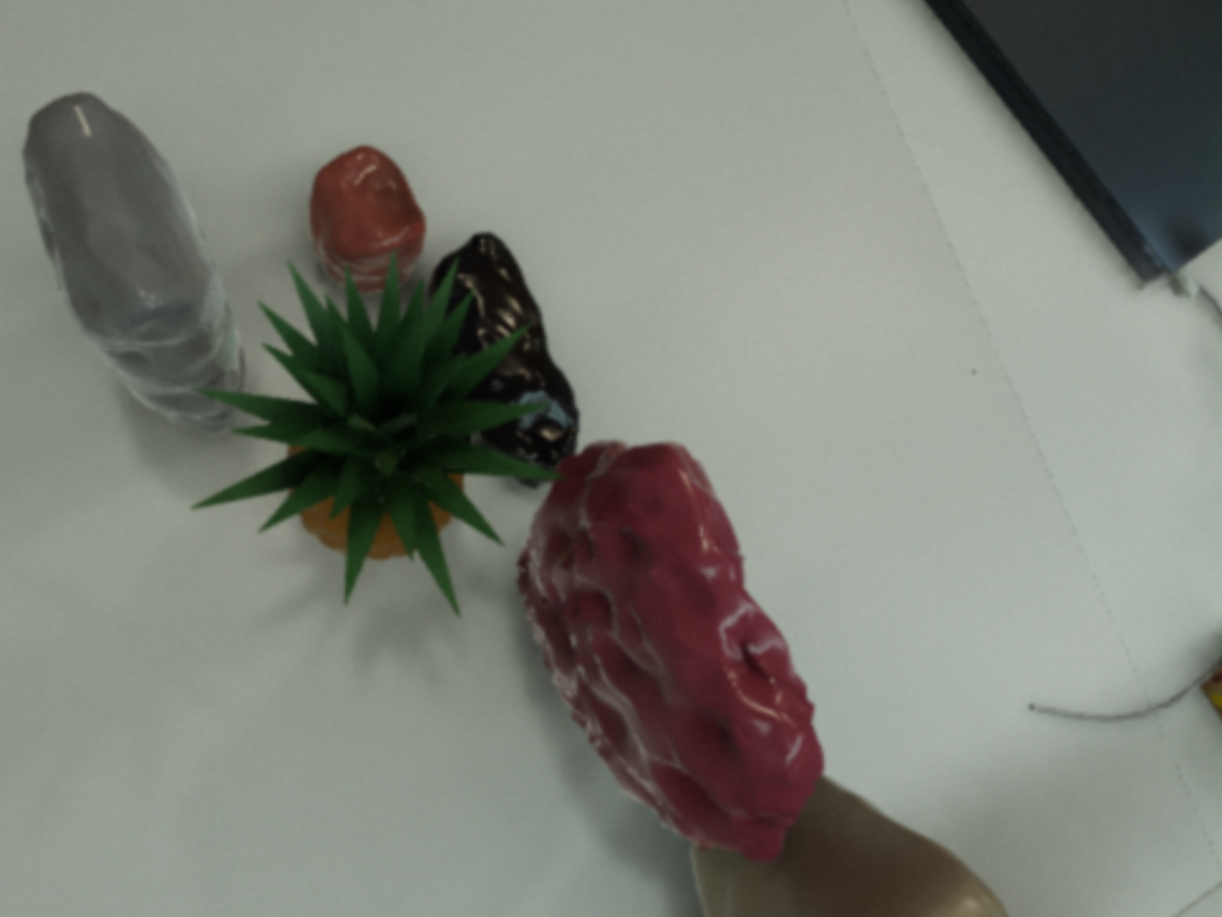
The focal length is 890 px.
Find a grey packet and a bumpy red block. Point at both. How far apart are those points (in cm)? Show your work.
Grey packet: pixel (112, 190), depth ≈ 27.5 cm
Bumpy red block: pixel (666, 668), depth ≈ 27.6 cm
Gap in the image plane ≈ 22.7 cm
Depth gap = 27.6 - 27.5 = 0.1 cm
Straight-line distance = √(gap in the image plane² + depth gap²) = √(22.7² + 0.1²) = 22.7 cm
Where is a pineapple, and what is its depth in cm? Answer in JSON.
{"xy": [414, 462], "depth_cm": 28.3}
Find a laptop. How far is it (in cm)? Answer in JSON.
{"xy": [1193, 51], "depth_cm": 56.6}
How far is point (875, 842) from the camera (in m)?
0.31
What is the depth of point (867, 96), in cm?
57.8
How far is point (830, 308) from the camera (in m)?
0.54
